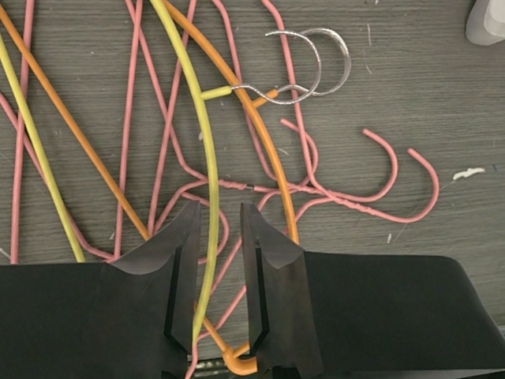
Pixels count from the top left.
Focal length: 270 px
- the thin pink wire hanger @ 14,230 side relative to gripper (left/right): Left.
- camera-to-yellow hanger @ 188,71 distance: 16.9cm.
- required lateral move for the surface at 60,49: Left.
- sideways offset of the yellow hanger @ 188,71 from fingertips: 2.0cm left.
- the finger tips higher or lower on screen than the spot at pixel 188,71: Lower.
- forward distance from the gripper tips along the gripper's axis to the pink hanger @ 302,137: 6.6cm.
